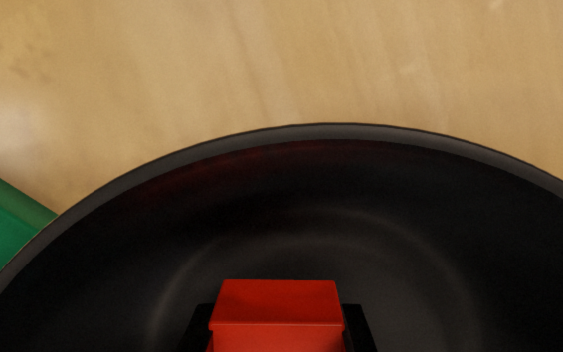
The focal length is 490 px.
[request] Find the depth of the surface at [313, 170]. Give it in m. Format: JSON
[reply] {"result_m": 0.131}
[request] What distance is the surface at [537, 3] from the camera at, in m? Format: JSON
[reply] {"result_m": 0.143}
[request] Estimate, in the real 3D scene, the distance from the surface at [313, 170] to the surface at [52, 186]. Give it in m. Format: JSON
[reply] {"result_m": 0.085}
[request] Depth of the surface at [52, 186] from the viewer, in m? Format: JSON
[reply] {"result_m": 0.155}
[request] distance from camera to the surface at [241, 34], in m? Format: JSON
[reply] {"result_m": 0.146}
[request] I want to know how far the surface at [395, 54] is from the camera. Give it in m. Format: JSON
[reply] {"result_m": 0.146}
